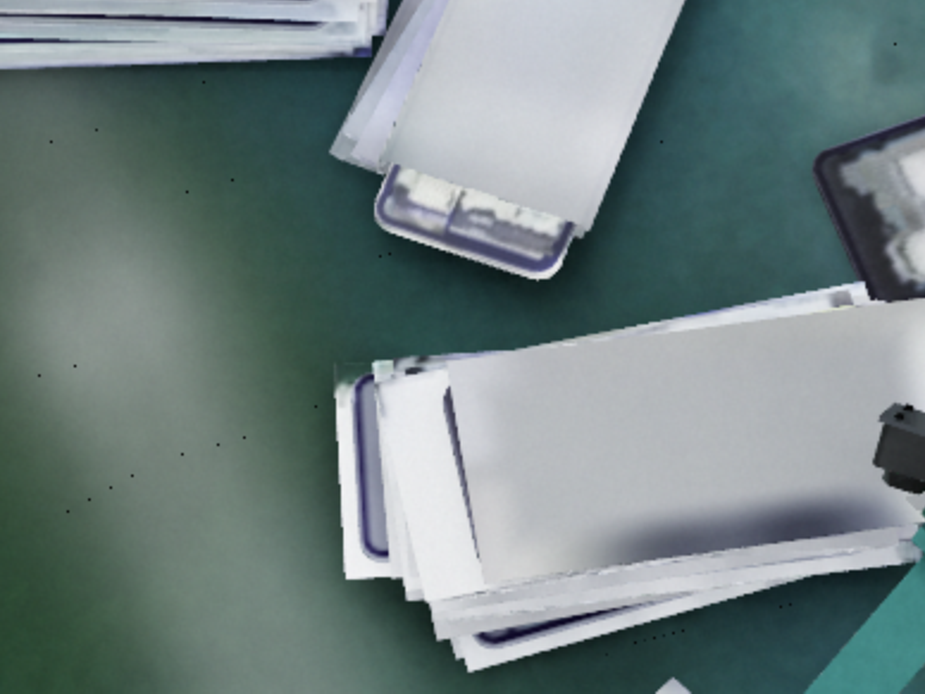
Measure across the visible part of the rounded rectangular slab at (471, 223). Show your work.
Physical size ≈ 7.7 cm
Edges: (379, 193), (564, 255)
Size in pixels = √((564 - 379)² + (255 - 193)²) = 195 px
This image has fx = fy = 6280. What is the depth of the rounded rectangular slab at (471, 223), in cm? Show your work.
Distance = focal length × physical size / size in pixels = 6280 × 7.7 / 195 = 248.0 cm
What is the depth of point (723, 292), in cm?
244.5
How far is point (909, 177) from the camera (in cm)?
246.1
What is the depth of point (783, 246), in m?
2.45
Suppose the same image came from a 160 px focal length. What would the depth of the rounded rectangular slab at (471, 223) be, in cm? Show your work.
Distance = focal length × physical size / size in pixels = 160 × 7.7 / 195 = 6.3 cm
